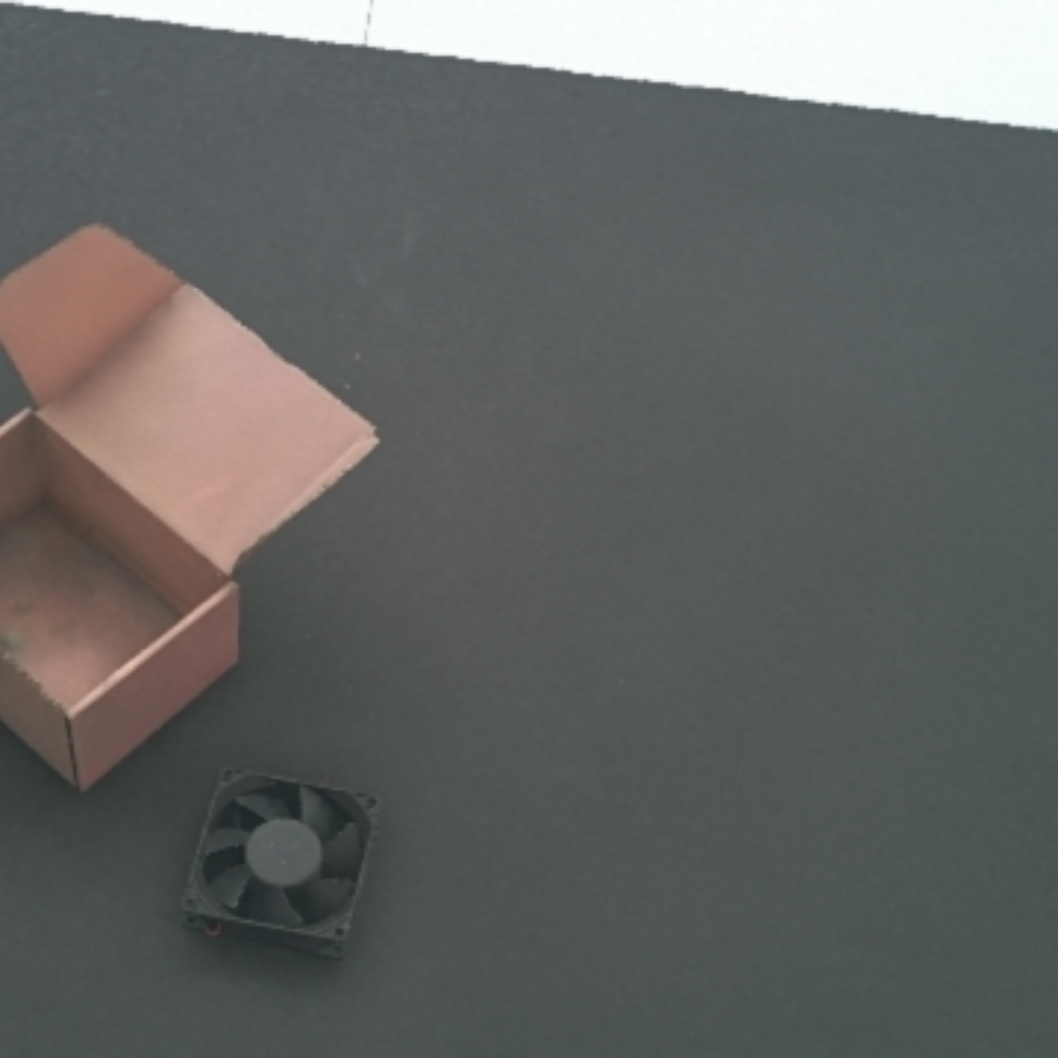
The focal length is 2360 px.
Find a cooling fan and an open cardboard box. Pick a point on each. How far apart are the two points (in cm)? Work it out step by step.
Cooling fan: at (318, 877), depth ≈ 130.8 cm
Open cardboard box: at (168, 409), depth ≈ 137.8 cm
Offset in the image plane ≈ 27.8 cm
Depth offset = 137.8 − 130.8 = 7.0 cm
Total distance = √(offset in the image plane² + depth offset²) = √(27.8² + 7.0²) = 28.7 cm
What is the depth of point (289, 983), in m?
1.283
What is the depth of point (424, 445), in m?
1.499
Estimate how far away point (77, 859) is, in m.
1.315
